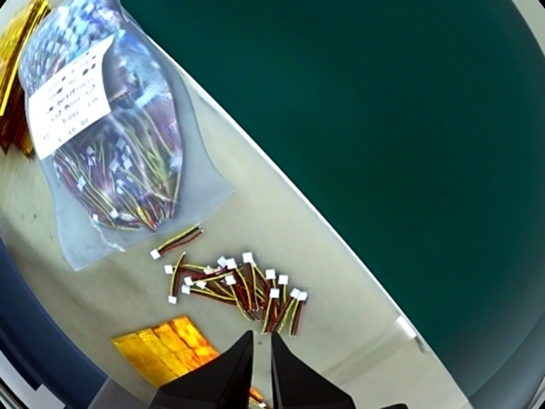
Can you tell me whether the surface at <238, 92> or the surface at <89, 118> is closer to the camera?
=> The surface at <89, 118>
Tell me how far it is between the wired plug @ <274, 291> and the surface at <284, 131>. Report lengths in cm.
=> ~11.9 centimetres
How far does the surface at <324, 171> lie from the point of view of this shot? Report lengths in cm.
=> ~16.8 centimetres
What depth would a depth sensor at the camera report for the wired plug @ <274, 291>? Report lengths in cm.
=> ~16.5 centimetres
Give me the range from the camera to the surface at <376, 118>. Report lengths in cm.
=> ~16.1 centimetres
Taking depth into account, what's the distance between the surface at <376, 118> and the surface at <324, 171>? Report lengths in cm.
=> ~6.2 centimetres
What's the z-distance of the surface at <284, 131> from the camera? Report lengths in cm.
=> ~16.2 centimetres
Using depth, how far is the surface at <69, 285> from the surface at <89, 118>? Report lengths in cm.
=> ~19.9 centimetres
